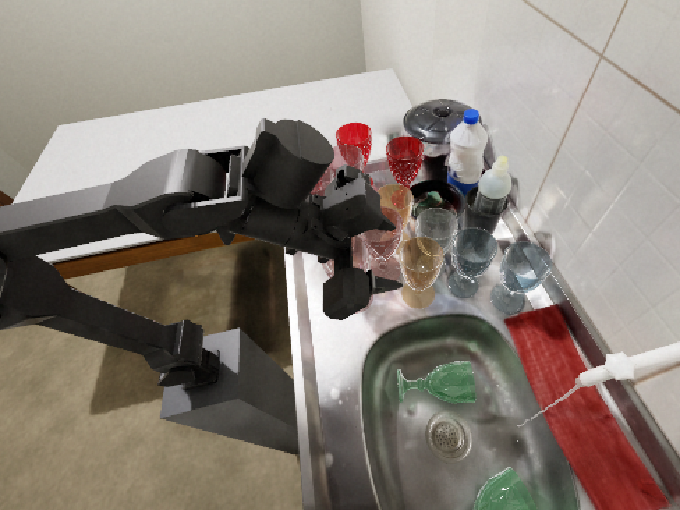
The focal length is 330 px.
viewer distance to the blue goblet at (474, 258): 63.5 centimetres
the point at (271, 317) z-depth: 180.7 centimetres
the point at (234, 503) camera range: 138.1 centimetres
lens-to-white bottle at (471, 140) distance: 63.3 centimetres
